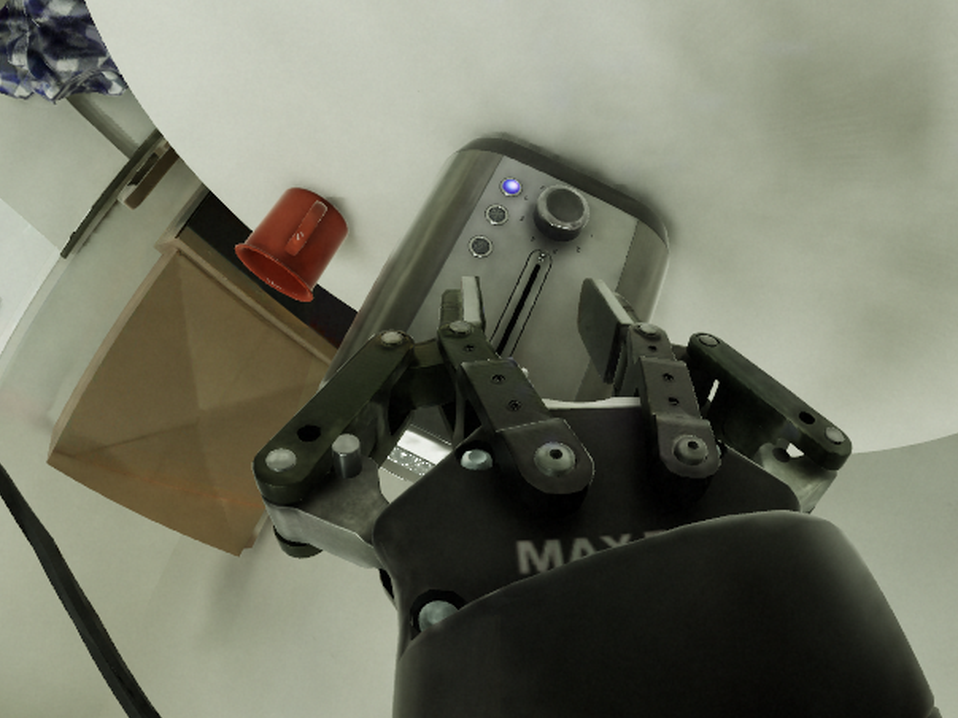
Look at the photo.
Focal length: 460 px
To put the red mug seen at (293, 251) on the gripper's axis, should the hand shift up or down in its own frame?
It's down in the gripper's frame.
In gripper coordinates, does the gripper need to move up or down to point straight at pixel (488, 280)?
It's down.
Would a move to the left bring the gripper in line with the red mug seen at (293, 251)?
yes
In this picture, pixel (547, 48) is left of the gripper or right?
That's right.
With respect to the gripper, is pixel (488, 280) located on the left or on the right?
Left!
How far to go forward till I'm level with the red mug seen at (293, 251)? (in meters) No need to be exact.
Close to 0.21 meters.
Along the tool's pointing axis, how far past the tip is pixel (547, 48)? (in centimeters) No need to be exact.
Around 7 centimeters to go.
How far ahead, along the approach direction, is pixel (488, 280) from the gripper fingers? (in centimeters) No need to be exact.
It's 4 centimeters.
